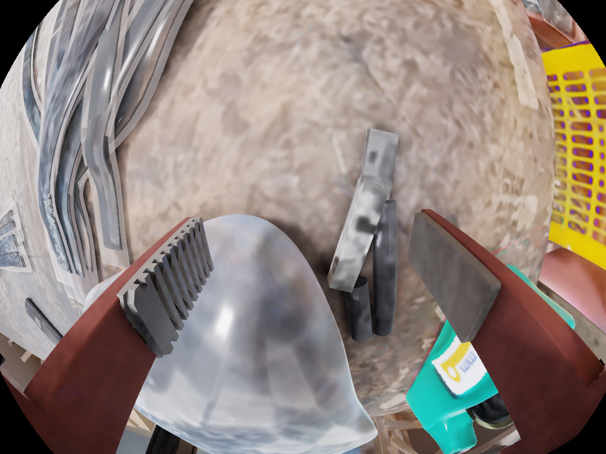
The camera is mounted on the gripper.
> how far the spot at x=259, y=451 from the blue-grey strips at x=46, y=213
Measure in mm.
I get 271 millimeters.
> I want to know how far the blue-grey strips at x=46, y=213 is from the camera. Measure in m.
Roughly 0.125 meters.
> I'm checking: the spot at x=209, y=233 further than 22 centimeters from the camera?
no
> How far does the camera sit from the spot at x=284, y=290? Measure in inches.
That's 4.5 inches.
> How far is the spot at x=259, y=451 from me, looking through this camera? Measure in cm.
The spot at x=259, y=451 sits about 10.5 centimeters away.
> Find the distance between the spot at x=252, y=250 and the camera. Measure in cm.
Estimated at 11.6 centimeters.
